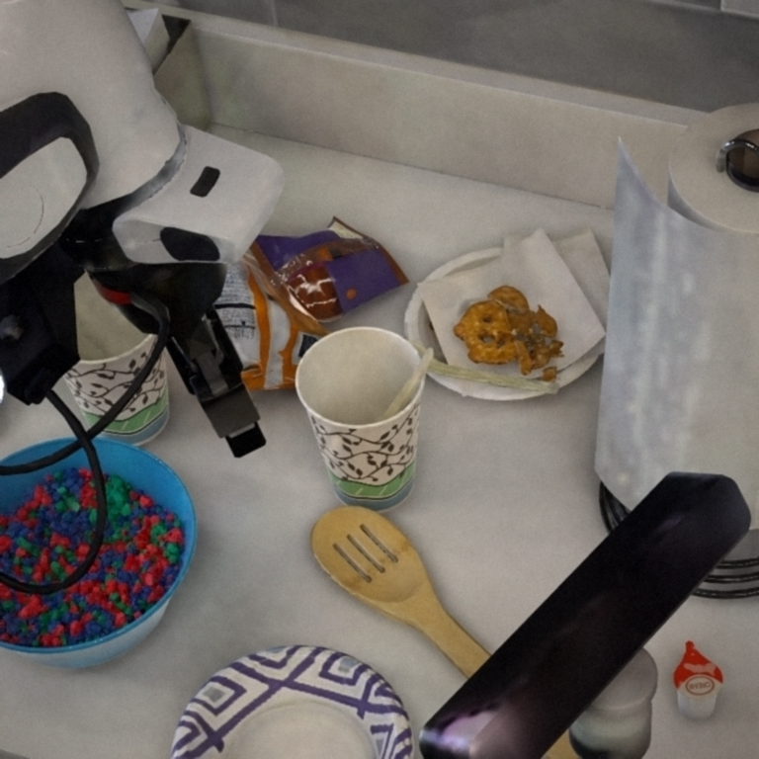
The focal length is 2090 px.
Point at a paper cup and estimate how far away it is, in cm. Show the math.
Location: (346, 387)
Edges: (307, 413), (418, 424)
Size in pixels = √((418 − 307)² + (424 − 413)²) = 112 px
True size ≈ 7.7 cm
Distance from the camera = focal length × true size ÷ size in pixels = 2090 × 7.7 ÷ 112 = 143.7 cm
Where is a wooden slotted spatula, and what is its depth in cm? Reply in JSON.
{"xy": [415, 596], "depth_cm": 141.1}
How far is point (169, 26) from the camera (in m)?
1.67
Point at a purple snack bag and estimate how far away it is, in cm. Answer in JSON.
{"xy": [311, 267], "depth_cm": 157.3}
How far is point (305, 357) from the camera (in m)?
1.42
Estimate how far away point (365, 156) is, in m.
1.70
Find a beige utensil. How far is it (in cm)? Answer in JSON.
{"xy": [417, 373], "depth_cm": 139.7}
